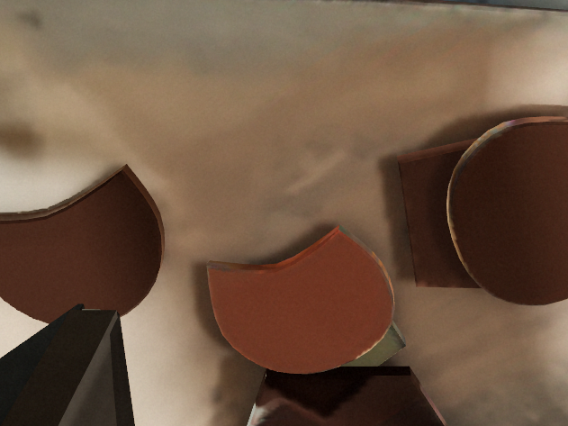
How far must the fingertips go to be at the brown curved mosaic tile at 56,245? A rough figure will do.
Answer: 11 centimetres
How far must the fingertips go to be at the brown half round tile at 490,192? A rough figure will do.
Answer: 8 centimetres
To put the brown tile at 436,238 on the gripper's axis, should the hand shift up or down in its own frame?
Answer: down
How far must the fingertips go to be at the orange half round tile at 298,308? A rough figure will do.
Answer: 8 centimetres
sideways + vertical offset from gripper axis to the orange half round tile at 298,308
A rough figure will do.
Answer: left by 2 centimetres / down by 4 centimetres
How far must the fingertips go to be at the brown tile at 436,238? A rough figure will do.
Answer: 8 centimetres
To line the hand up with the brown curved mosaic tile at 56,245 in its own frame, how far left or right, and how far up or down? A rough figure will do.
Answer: left by 7 centimetres / down by 2 centimetres
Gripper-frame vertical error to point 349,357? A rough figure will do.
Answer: down by 5 centimetres
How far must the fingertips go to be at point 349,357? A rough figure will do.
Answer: 9 centimetres
